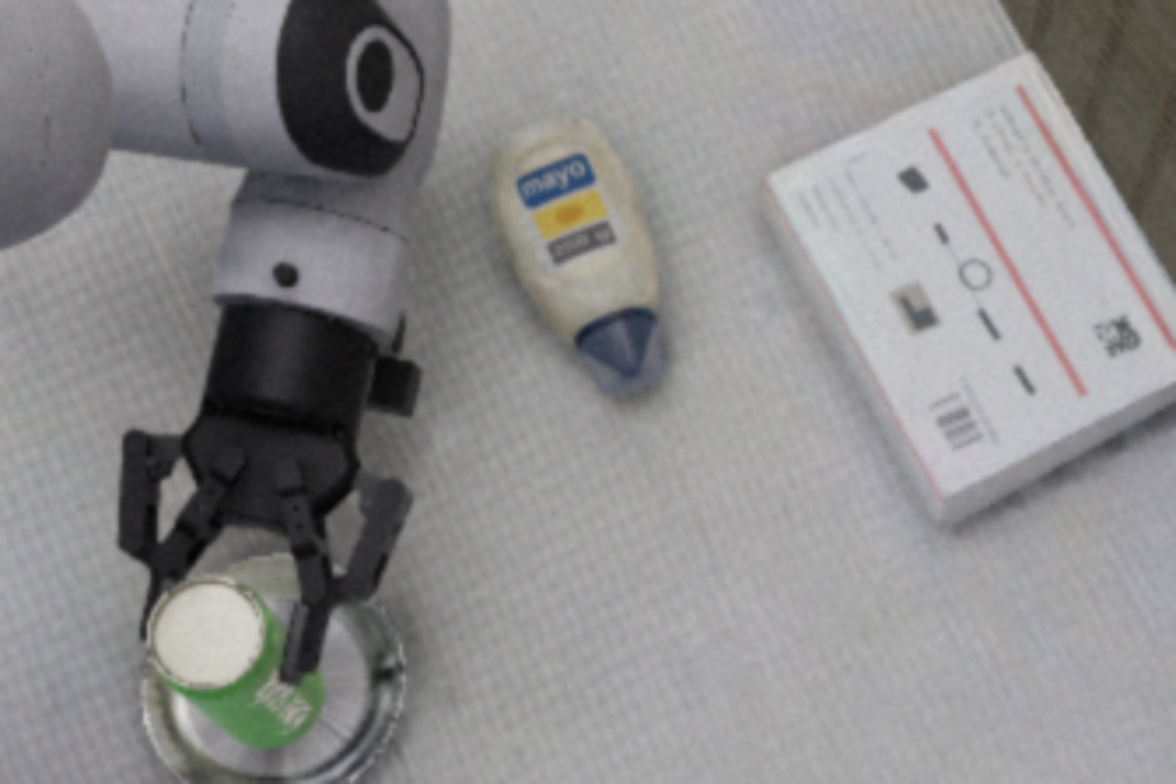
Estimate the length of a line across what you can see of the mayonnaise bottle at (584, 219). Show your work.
Actual size ≈ 7.7 cm
Edge pixels: (504, 251), (639, 198)
Size in pixels = √((639 − 504)² + (251 − 198)²) = 145 px
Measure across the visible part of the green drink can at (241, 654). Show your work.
Actual size ≈ 5.4 cm
Edge pixels: (192, 704), (278, 619)
Size in pixels = √((278 − 192)² + (704 − 619)²) = 121 px
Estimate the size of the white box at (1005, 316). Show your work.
Actual size ≈ 20.8 cm
Edge pixels: (890, 115), (1082, 450)
Size in pixels = √((1082 − 890)² + (450 − 115)²) = 386 px
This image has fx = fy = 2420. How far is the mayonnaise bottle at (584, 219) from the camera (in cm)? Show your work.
Distance = focal length × actual size / size in pixels = 2420 × 7.7 / 145 = 128.5 cm
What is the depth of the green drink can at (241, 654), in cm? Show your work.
Distance = focal length × actual size / size in pixels = 2420 × 5.4 / 121 = 108.0 cm
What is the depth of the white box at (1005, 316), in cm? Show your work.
Distance = focal length × actual size / size in pixels = 2420 × 20.8 / 386 = 130.4 cm
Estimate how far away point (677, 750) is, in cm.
125.1
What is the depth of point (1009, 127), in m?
1.291
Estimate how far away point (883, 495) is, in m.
1.285
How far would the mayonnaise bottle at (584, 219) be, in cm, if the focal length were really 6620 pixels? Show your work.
Distance = focal length × actual size / size in pixels = 6620 × 7.7 / 145 = 351.5 cm
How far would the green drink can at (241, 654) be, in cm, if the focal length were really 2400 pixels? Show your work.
Distance = focal length × actual size / size in pixels = 2400 × 5.4 / 121 = 107.1 cm
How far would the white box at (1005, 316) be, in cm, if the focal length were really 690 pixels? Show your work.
Distance = focal length × actual size / size in pixels = 690 × 20.8 / 386 = 37.2 cm
